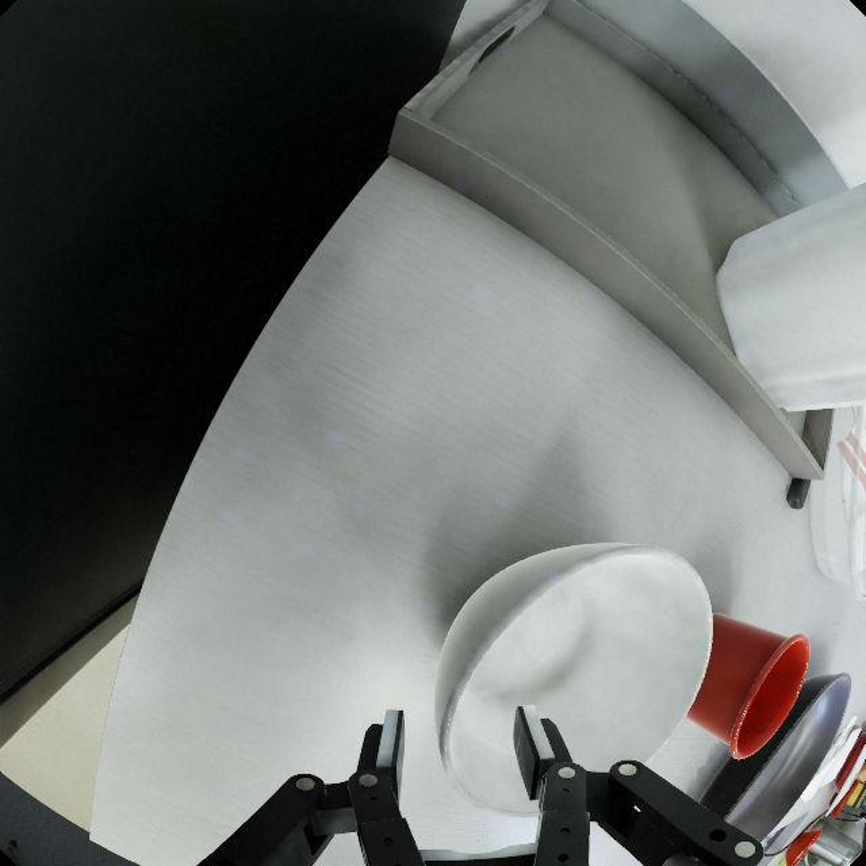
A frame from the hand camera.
- the point at (x=183, y=669) offset from gripper (L/R): Left: 5 inches.
- L/R of the grey tray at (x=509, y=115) w.r.t. gripper: Right.
- left/right shift for the point at (x=528, y=168): Right: 2 inches.
- fingertip offset to the point at (x=506, y=830): Right: 2 inches, down: 7 inches and forward: 3 inches.
- TCP to the grey tray along tool axis: 2 inches.
- the point at (x=528, y=168) distance along gripper axis: 2 inches.
